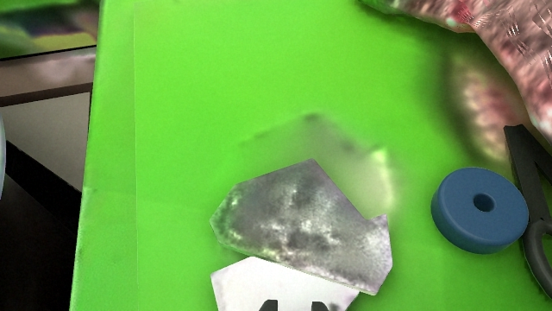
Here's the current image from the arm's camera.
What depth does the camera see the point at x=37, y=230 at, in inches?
That's 9.3 in.

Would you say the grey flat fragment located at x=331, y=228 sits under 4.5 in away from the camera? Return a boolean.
false

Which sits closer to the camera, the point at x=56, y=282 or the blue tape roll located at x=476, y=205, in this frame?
Looks like the blue tape roll located at x=476, y=205.

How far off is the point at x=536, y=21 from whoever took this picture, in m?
Somewhere near 0.153 m.

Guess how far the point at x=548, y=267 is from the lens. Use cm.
The depth is 13.8 cm.

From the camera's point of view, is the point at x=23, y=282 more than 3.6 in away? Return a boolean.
true

